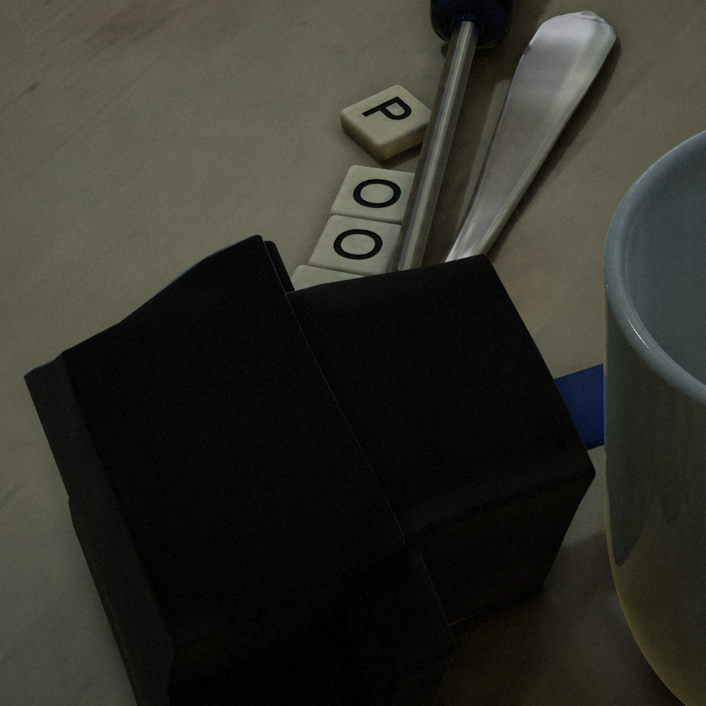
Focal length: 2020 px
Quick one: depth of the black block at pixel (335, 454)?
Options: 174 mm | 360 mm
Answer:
360 mm
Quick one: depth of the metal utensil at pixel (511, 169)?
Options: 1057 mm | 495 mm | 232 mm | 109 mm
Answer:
495 mm
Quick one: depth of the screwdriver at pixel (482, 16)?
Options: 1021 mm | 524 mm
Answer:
524 mm
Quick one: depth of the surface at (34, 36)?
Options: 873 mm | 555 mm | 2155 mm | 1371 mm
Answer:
555 mm
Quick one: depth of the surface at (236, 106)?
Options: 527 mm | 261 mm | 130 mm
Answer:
527 mm
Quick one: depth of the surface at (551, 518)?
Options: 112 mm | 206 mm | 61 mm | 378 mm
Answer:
378 mm
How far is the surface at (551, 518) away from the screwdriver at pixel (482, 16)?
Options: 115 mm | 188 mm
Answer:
188 mm
